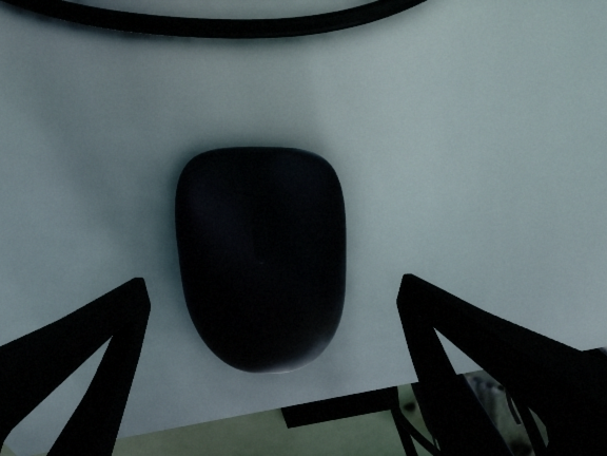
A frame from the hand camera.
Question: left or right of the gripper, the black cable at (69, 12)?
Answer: Left

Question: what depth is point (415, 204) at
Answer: 14.0 centimetres

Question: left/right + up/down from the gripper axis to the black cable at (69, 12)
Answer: Left by 6.2 centimetres, then up by 8.4 centimetres

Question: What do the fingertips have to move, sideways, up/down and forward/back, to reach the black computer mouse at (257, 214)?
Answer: Left by 0.5 centimetres, then up by 2.7 centimetres, then forward by 0.6 centimetres

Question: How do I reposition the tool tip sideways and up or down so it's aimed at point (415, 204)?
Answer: Right by 6.1 centimetres, then up by 1.5 centimetres

